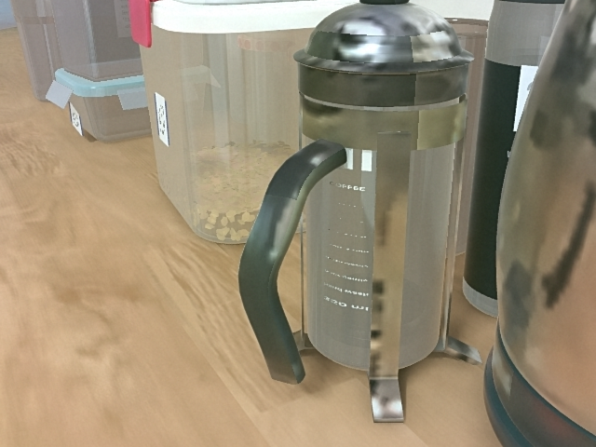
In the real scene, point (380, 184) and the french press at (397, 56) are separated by 4.5 centimetres, point to point.
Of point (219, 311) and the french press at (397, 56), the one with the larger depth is point (219, 311).
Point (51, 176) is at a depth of 52.9 centimetres.
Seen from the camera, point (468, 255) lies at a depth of 32.9 centimetres.
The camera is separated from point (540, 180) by 19.9 centimetres.
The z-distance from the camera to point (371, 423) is 25.8 centimetres.
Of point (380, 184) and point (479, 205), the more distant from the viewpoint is point (479, 205).
